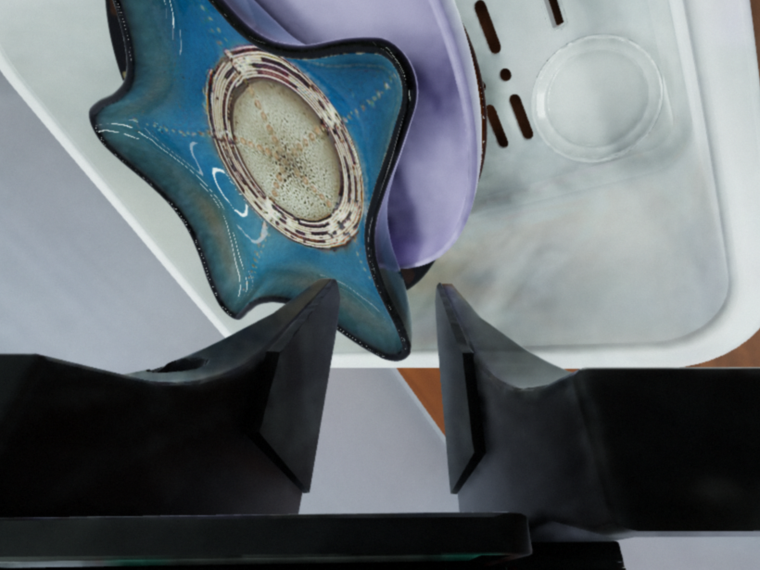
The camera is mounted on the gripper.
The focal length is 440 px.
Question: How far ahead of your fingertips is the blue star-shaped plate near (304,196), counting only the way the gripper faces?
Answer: approximately 0.087 meters

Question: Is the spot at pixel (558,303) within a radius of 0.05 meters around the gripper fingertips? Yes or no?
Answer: no

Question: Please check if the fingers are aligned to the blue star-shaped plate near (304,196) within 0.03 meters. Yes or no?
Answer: no

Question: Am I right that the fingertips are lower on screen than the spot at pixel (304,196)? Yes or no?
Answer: yes

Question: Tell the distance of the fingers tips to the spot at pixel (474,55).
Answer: approximately 0.147 meters

